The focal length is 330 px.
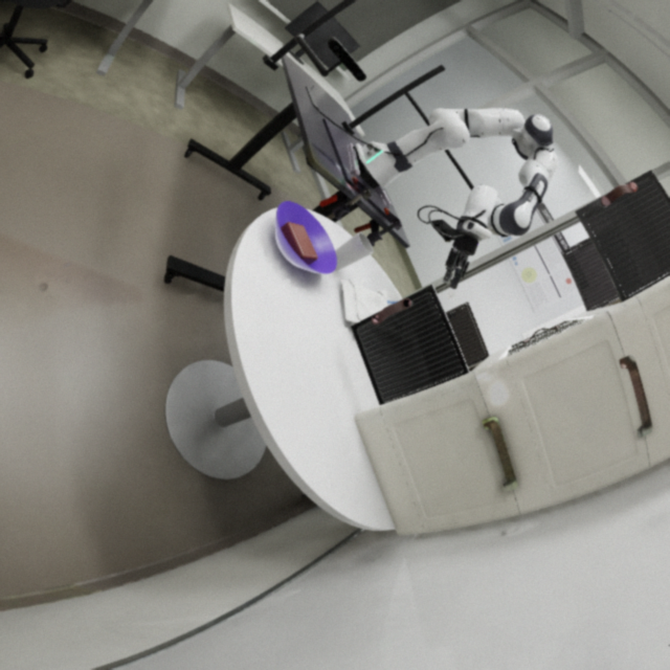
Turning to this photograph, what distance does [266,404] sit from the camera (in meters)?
0.50

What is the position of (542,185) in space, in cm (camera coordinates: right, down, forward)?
(64.9, -46.6, 81.6)

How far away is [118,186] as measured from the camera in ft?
3.98

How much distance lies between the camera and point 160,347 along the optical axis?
1.16m

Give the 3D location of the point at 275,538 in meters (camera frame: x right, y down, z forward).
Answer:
(-0.195, 0.670, 0.933)

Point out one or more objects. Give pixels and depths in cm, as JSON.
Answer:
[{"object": "white storage cabinet", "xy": [444, 401], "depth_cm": 57.2}, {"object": "cup", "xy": [357, 245], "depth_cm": 81.9}, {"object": "purple round dish", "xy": [292, 208], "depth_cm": 75.1}]

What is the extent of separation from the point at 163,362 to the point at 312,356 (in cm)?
78.6

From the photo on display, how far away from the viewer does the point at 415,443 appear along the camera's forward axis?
23.83 inches

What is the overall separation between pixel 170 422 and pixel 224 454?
25.4 cm

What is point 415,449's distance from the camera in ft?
1.99

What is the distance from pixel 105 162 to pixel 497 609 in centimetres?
197.8

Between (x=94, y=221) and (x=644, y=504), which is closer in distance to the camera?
(x=644, y=504)

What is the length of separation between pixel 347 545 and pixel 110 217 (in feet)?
4.92

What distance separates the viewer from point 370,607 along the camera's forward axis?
0.38 metres

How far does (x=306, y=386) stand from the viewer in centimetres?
59.8

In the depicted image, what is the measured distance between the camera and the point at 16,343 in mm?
688

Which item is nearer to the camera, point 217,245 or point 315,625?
point 315,625

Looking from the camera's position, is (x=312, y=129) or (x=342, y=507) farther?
(x=312, y=129)
